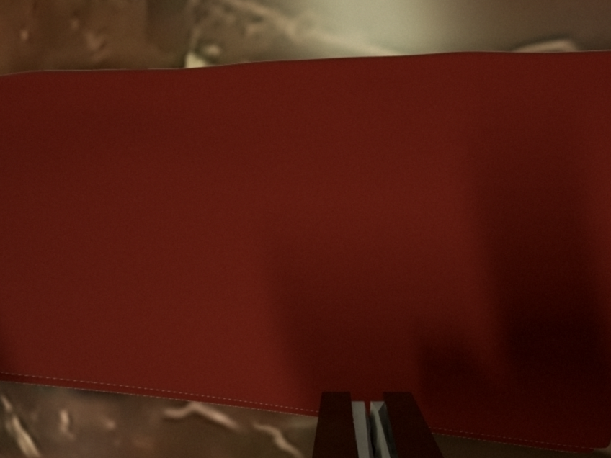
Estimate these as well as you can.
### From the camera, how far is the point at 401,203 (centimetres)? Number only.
13.4

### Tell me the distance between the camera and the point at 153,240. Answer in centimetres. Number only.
16.1

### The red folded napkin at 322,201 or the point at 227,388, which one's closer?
red folded napkin at 322,201

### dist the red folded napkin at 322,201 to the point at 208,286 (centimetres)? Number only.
5.4

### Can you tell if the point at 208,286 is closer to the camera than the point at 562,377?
Nope

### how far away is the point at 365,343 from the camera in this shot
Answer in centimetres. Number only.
15.0

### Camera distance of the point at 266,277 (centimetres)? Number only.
15.3

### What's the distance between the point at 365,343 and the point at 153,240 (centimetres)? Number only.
8.5

